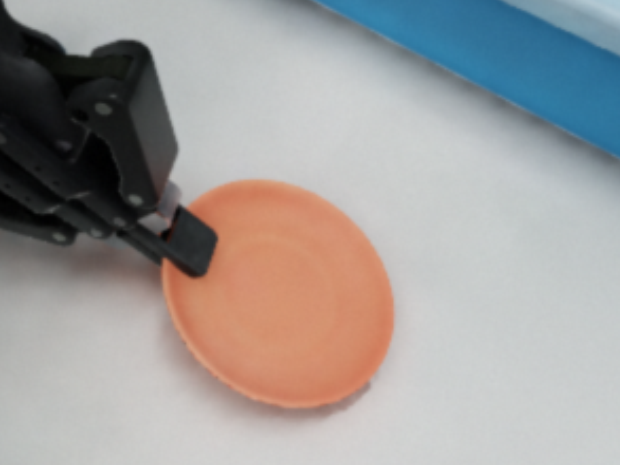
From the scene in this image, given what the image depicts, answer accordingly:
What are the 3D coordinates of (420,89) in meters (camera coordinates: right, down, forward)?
(0.053, -0.070, 0.490)

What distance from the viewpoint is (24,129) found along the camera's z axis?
0.325 metres

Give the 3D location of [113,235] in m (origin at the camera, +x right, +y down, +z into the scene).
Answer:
(-0.076, 0.001, 0.376)

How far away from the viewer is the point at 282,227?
1.358 ft

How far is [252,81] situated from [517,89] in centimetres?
12.4

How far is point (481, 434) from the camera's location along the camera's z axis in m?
0.398

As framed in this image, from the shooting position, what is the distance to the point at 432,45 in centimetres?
48.3

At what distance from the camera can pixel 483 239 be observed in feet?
1.466

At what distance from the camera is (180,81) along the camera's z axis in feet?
1.562

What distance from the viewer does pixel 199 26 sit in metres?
0.497

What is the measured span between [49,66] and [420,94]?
0.736 ft

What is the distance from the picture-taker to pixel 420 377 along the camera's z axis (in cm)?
40.8
